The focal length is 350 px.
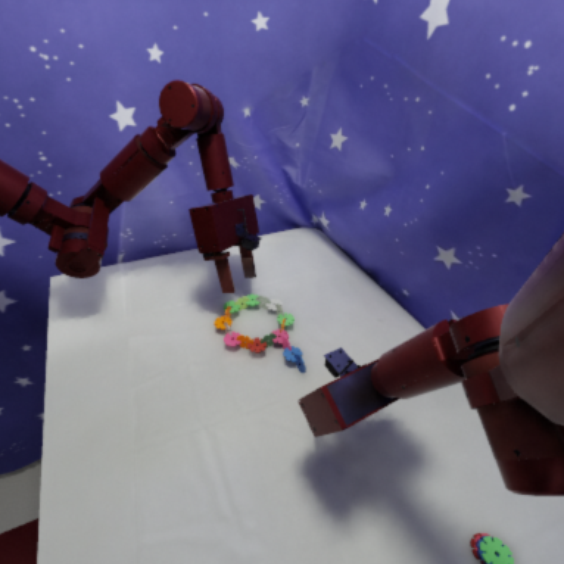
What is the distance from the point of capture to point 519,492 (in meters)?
0.198

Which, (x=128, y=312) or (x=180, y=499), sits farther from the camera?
(x=128, y=312)

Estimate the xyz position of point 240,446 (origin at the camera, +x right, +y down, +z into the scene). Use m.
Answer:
(-0.059, 0.228, 0.481)

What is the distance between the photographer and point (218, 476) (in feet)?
1.473

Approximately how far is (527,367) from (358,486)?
0.401m

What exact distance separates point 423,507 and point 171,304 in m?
0.525

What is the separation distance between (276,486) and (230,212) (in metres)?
0.406

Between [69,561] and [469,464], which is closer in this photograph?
[69,561]

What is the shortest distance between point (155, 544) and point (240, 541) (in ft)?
0.317

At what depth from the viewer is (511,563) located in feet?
1.286

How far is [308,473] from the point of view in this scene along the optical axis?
461mm

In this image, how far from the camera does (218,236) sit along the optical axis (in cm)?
54.7

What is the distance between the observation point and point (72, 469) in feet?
1.451

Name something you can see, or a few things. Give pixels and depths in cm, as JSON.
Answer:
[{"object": "green snowflake block", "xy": [491, 548], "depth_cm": 40.1}]

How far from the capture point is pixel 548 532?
430 millimetres

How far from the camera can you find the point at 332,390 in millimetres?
339

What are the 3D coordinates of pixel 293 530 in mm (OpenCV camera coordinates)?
(12, 291, 409)

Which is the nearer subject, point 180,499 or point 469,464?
point 180,499
